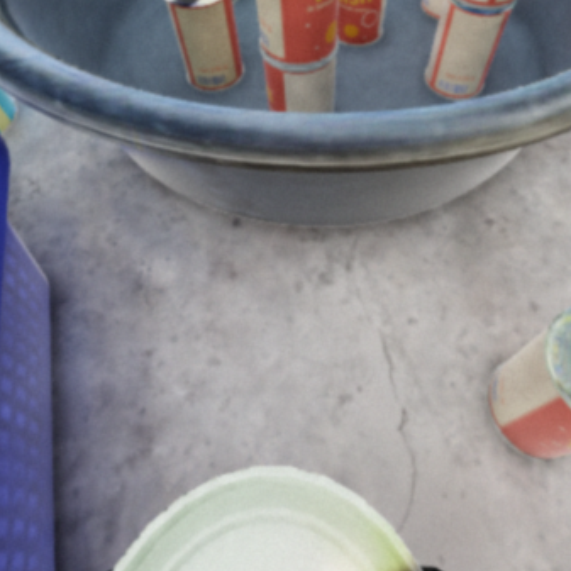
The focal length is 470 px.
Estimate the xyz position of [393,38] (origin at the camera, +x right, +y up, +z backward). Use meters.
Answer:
(0.103, 0.241, -0.387)

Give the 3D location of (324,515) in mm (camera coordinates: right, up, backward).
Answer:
(7, -31, -85)

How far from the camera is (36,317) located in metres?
0.29

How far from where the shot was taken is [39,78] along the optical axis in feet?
0.62

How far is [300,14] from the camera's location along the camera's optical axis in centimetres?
22.4

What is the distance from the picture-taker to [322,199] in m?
0.27

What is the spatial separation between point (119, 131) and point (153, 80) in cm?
23.9

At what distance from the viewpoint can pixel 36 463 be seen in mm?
261

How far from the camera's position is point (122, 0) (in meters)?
0.42

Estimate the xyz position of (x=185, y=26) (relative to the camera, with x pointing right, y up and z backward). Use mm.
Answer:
(-75, 199, -311)

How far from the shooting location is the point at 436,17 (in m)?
0.39

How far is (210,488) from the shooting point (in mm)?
84

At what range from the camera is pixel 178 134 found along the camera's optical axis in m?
0.17

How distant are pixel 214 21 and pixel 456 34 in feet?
0.59
